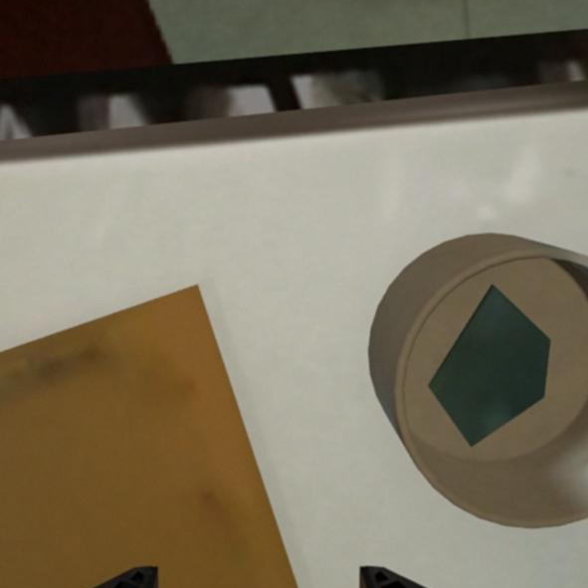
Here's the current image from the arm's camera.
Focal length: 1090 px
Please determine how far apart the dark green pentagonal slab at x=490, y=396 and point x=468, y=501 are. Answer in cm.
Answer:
4.4
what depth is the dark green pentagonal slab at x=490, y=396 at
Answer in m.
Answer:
0.264
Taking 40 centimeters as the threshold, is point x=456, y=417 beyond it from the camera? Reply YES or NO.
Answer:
NO
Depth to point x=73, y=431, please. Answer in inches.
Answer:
10.4
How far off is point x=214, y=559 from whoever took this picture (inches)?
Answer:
10.6
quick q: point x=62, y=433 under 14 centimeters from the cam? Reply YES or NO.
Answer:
NO
